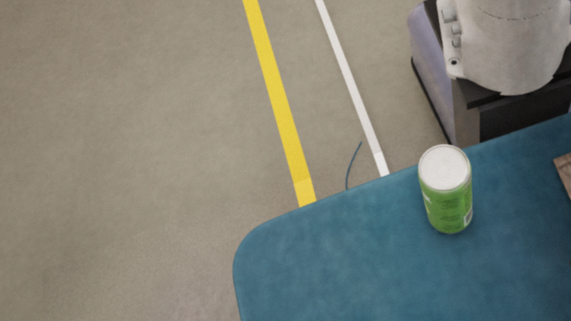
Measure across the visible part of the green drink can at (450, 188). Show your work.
Physical size ≈ 5.4 cm
Opposite edges: (421, 189), (471, 188)
Size in the image = √((471 − 421)² + (189 − 188)²) = 50 px
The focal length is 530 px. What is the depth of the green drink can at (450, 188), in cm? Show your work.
Distance = focal length × physical size / size in the image = 530 × 5.4 / 50 = 57.2 cm
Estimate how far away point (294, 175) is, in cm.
160.2
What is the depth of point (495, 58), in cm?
69.1
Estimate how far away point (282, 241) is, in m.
0.721
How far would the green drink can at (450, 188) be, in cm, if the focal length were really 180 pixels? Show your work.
Distance = focal length × physical size / size in the image = 180 × 5.4 / 50 = 19.4 cm
